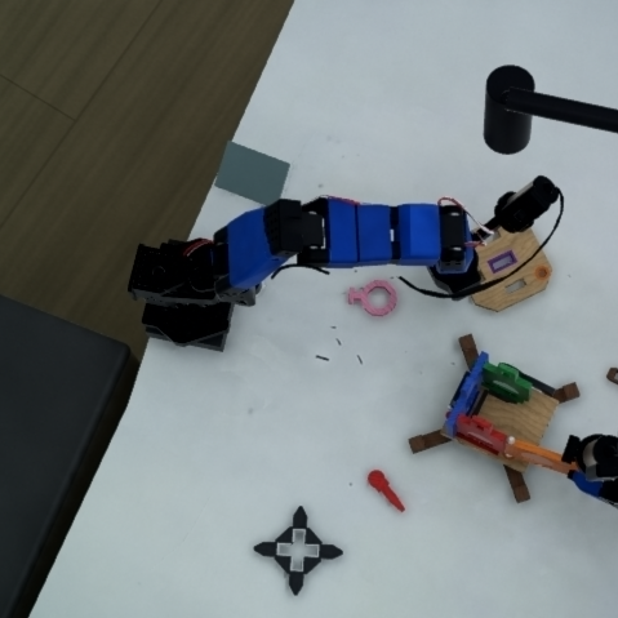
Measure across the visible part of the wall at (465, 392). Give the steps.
Real size ≈ 8.4 cm
Edge pixels: (446, 430), (486, 353)
Size in the image = sqrt((486 - 446)^2 + (430 - 353)^2) = 87 px
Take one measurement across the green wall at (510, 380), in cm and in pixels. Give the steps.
Real size ≈ 5.2 cm
Edge pixels: (482, 367), (531, 390)
Size in the image = sqrt((531 - 482)^2 + (390 - 367)^2) = 54 px
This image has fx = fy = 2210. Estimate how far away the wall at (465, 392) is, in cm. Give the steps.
Distance from the camera = focal length * real size / size in the image = 2210 * 8.4 / 87 = 213.4 cm
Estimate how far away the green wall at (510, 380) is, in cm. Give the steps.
Distance from the camera = focal length * real size / size in the image = 2210 * 5.2 / 54 = 212.8 cm
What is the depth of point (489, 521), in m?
2.171
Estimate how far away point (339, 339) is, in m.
2.224
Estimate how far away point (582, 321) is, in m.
2.220
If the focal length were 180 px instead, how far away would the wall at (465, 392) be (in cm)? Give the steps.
Distance from the camera = focal length * real size / size in the image = 180 * 8.4 / 87 = 17.4 cm
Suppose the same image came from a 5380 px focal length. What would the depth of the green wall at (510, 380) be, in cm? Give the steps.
Distance from the camera = focal length * real size / size in the image = 5380 * 5.2 / 54 = 518.1 cm
